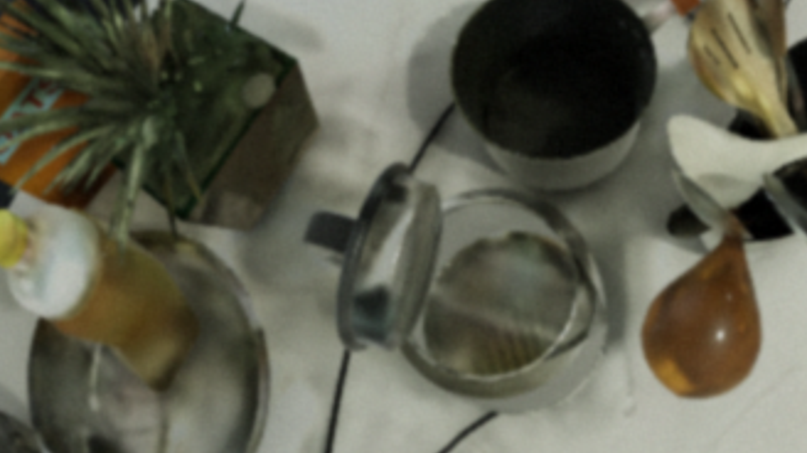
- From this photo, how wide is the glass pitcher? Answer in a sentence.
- The physical width of the glass pitcher comes out to 12.3cm.
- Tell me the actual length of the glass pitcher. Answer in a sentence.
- Based on the photo, the length of the glass pitcher is estimated at 21.1cm.
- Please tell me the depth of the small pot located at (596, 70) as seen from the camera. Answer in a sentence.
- The distance between the lens and the small pot located at (596, 70) is 68.6cm.
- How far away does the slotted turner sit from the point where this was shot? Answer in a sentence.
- The slotted turner appears at a camera distance of 43.9cm.
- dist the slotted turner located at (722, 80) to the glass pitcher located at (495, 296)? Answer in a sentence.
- Between the slotted turner located at (722, 80) and the glass pitcher located at (495, 296), the distance is 25.5cm.
